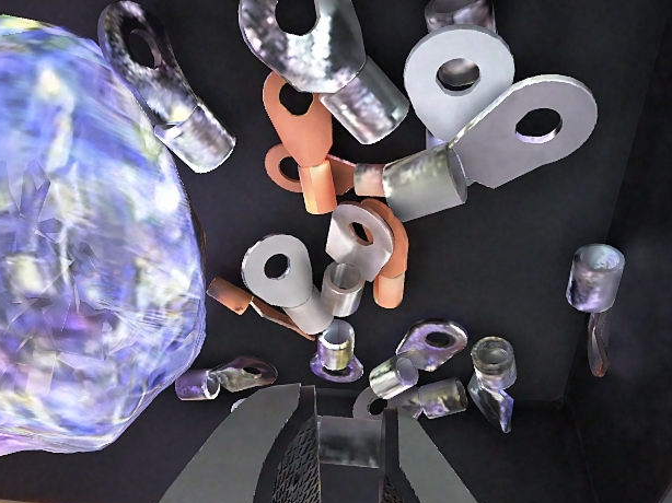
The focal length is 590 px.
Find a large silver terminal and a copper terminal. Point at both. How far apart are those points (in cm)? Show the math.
Large silver terminal: at (352, 92), depth ≈ 12.8 cm
Copper terminal: at (310, 153), depth ≈ 14.8 cm
Difference across the image ≈ 1.4 cm
Depth difference = 14.8 - 12.8 = 2.0 cm
Straight-line distance = √(difference across the image² + depth difference²) = √(1.4² + 2.0²) = 2.4 cm
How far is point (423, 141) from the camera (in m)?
0.153
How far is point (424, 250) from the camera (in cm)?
18.4
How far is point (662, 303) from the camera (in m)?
0.141
